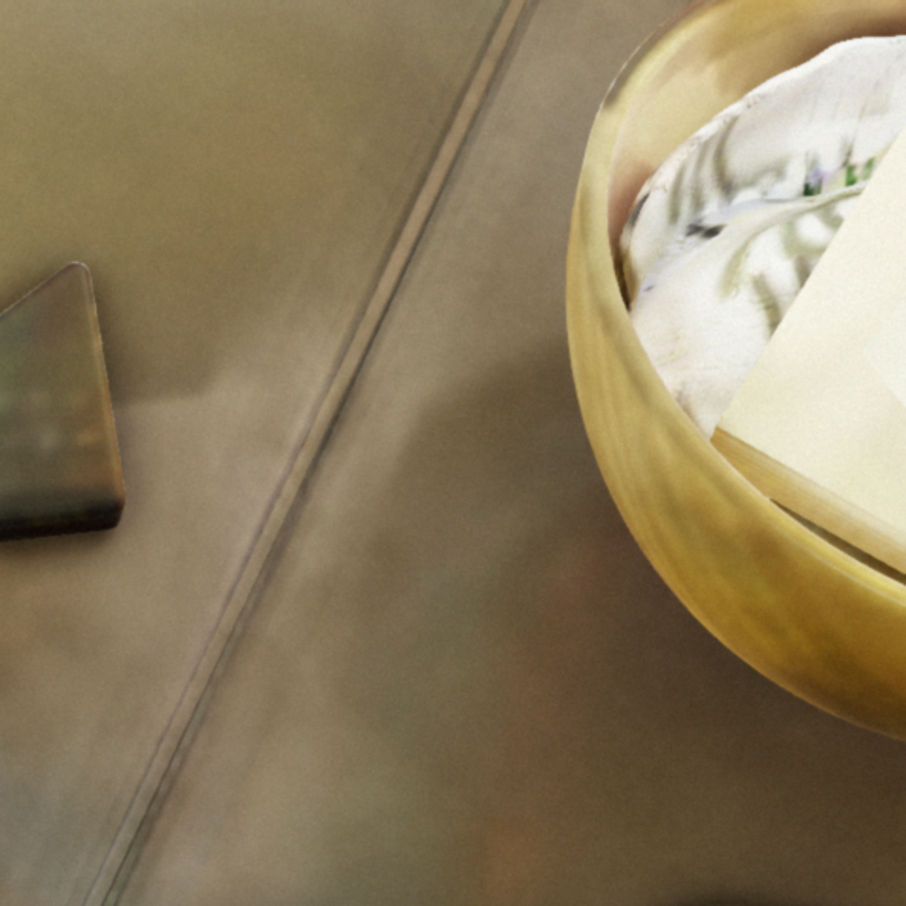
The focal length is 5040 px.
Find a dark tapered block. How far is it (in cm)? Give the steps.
Pixel: (49, 387)
Opposite edges: (10, 307), (47, 536)
Size in the image = sqrt((47 - 10)^2 + (536 - 307)^2) = 232 px
Real size: about 7.8 cm
Distance from the camera = focal length * real size / size in the image = 5040 * 7.8 / 232 = 169.4 cm
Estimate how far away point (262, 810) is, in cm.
157.1
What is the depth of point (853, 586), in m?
1.442
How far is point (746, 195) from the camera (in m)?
1.618
